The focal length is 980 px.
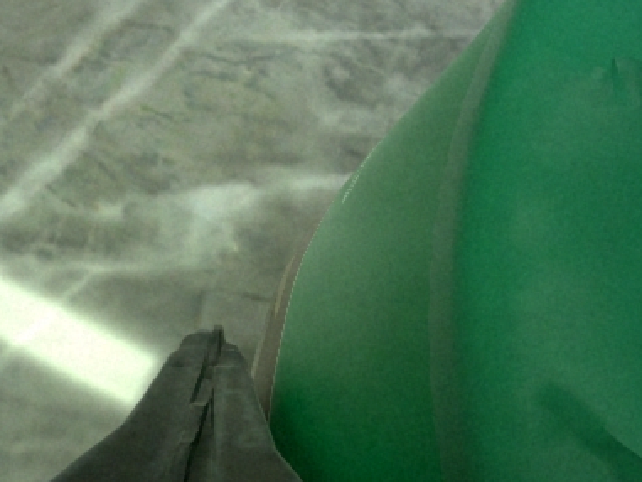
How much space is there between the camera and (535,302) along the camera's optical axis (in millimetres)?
66

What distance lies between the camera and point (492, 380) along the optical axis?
0.218 ft

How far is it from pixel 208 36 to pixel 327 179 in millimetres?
36

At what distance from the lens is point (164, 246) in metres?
0.172

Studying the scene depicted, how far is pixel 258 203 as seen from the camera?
0.581ft

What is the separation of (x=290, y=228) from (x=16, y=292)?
5.0cm

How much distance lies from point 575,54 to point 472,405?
0.086ft

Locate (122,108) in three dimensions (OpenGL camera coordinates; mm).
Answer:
(-36, 24, -177)

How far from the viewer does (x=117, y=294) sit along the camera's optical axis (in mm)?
168

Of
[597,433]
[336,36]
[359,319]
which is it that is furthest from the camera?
[336,36]

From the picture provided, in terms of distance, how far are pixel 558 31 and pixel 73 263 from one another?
4.48 inches

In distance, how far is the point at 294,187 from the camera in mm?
179

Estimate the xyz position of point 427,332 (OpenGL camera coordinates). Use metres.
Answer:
(0.008, -0.007, -0.076)

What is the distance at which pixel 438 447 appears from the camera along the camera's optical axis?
7.3 centimetres

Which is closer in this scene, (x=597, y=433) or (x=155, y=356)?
(x=597, y=433)

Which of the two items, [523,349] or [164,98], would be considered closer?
[523,349]

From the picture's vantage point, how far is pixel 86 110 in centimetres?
17.6

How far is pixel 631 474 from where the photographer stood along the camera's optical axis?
2.49 inches

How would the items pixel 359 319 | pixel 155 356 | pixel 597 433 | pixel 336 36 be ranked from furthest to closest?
pixel 336 36 → pixel 155 356 → pixel 359 319 → pixel 597 433

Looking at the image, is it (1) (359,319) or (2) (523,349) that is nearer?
(2) (523,349)

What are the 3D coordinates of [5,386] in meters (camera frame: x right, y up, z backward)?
(-0.053, -0.024, -0.160)

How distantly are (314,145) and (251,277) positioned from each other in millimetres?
28
